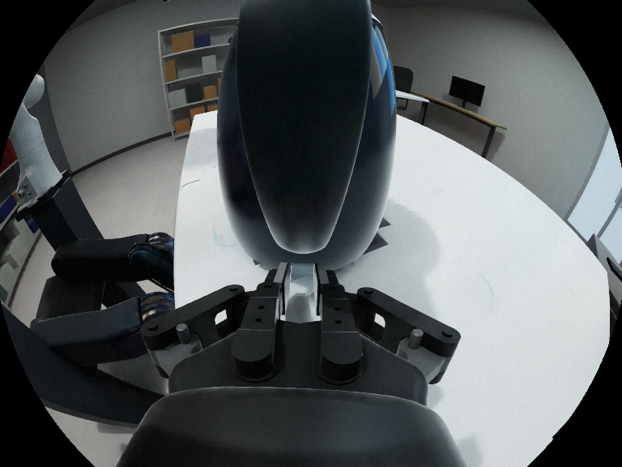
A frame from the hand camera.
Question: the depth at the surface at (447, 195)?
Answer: 11.7 inches

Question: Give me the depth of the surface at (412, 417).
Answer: 0.9 inches

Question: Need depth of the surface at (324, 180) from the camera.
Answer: 2.5 inches

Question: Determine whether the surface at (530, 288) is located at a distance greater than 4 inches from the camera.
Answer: yes

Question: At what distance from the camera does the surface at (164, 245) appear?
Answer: 19.0 inches

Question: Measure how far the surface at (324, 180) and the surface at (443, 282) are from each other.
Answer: 7.1 inches

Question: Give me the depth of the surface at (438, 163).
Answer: 15.6 inches

